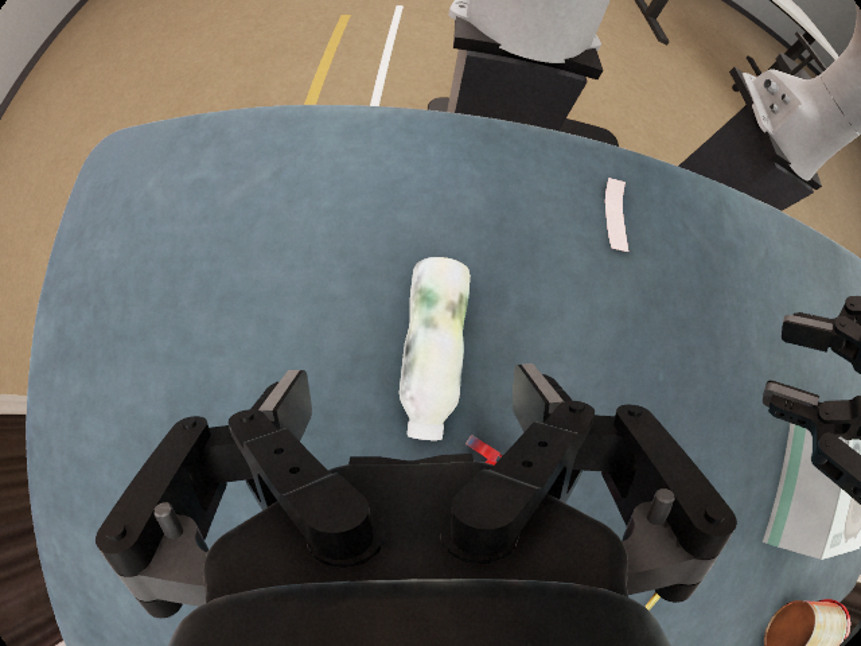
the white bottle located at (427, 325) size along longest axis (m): 0.10
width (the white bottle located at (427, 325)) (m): 0.04
